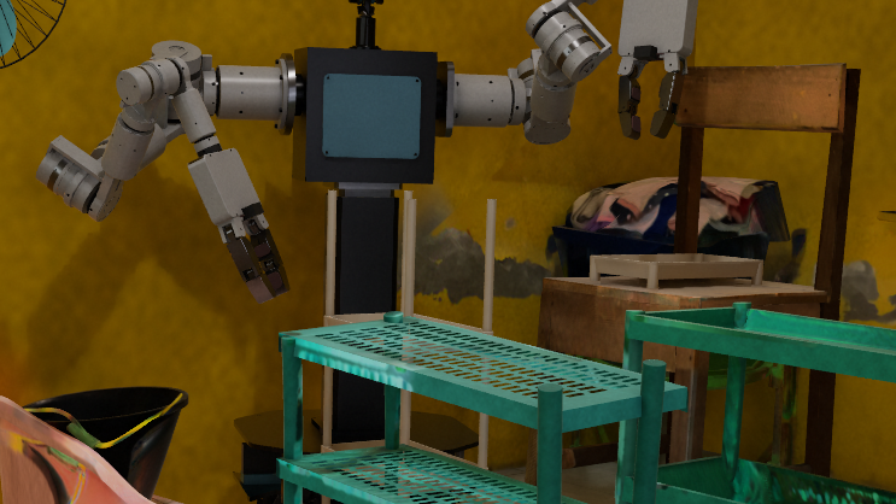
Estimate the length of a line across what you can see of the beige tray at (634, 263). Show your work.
True size ≈ 36.4 cm
Edges: (589, 272), (763, 269)
Apparent size = √((763 − 589)² + (272 − 269)²) = 174 px
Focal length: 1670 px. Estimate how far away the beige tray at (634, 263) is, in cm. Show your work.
Depth = focal length × true size ÷ apparent size = 1670 × 36.4 ÷ 174 = 349.4 cm
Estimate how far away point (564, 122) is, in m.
3.67
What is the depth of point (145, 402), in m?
2.91
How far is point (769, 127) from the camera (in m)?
3.45
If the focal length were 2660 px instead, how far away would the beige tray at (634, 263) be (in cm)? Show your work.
Depth = focal length × true size ÷ apparent size = 2660 × 36.4 ÷ 174 = 556.5 cm
